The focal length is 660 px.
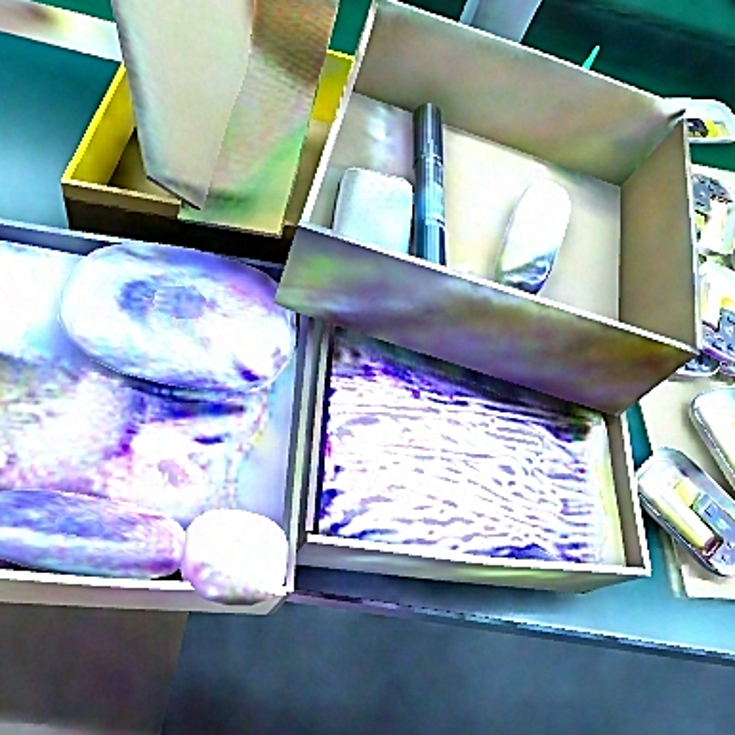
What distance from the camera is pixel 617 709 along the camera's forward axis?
112.7cm

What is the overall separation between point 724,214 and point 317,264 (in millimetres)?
403

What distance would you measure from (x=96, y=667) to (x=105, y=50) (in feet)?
1.873

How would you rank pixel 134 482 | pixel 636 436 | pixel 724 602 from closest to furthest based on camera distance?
pixel 134 482 < pixel 724 602 < pixel 636 436

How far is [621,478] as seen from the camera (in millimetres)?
383

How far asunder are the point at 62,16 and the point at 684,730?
4.417 feet

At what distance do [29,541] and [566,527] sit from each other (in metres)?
0.276

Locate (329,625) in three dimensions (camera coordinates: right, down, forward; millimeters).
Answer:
(-65, 429, 1063)

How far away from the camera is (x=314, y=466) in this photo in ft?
1.072

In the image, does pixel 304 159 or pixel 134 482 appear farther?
pixel 304 159

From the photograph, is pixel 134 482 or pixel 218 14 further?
pixel 218 14

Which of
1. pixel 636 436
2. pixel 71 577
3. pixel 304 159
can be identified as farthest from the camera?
pixel 304 159

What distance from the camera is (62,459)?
0.314 metres

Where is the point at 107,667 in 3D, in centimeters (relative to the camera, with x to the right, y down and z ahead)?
(-27.0, 31.2, 64.8)

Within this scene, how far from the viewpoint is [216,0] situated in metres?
0.396

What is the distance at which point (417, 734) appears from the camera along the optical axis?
1.017 metres

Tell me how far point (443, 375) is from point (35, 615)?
526 mm

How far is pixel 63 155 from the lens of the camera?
461 mm

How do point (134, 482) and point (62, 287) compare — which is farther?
point (62, 287)

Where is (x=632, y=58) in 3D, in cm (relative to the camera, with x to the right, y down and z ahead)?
(26.4, -30.7, 71.8)

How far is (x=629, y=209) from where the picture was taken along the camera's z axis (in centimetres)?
47.0

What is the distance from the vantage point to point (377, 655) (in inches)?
41.71

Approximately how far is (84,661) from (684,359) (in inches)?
24.40
